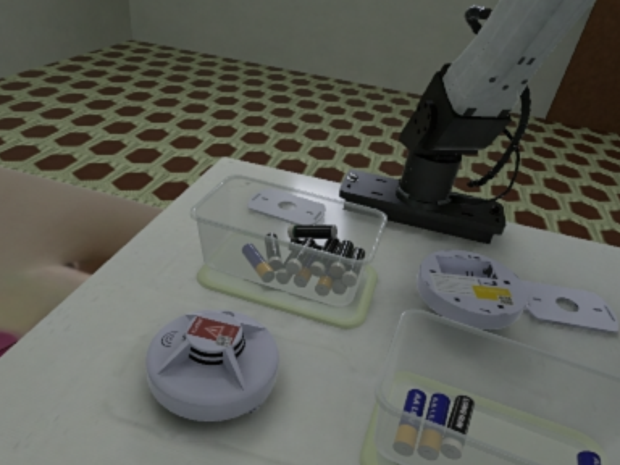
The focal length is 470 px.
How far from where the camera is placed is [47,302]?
3.584ft

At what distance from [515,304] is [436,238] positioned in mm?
169

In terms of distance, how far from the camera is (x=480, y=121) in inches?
18.88

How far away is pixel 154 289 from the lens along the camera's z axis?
420mm

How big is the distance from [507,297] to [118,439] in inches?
12.96

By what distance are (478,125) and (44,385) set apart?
1.466 ft

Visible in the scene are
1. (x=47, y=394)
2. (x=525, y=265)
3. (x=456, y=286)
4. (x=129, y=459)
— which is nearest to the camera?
(x=129, y=459)

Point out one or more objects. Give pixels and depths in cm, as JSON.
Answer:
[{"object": "pale lavender base plate", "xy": [591, 318], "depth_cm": 45.7}, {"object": "clear battery tray", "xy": [239, 205], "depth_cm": 50.0}, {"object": "pale green lid", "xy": [315, 309], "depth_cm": 42.1}, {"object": "pale lavender smoke detector", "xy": [457, 293], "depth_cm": 40.7}]

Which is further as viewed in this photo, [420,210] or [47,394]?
[420,210]

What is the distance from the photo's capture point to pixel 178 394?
0.982 ft

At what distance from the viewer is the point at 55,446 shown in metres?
0.282

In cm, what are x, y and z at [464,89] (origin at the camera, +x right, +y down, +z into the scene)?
(14.5, -13.2, 46.0)

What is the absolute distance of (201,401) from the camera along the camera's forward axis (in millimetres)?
297

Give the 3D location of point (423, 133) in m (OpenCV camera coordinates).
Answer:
(0.119, -0.102, 0.506)

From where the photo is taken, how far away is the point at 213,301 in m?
0.417

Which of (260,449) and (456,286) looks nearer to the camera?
(260,449)

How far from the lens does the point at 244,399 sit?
0.306 m

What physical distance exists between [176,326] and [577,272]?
1.461ft
